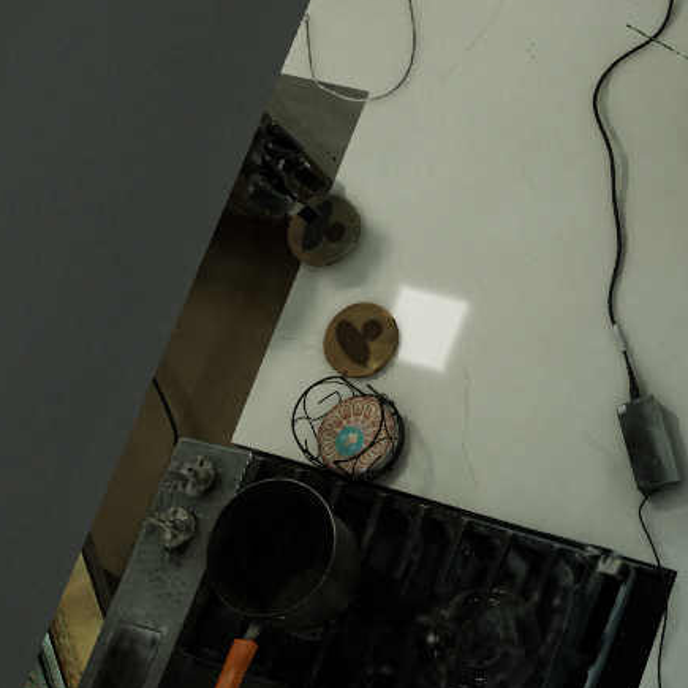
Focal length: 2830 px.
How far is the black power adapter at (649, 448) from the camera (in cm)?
335.5
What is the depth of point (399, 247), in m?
3.60
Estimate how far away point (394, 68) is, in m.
3.71
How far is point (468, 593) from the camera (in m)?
3.40
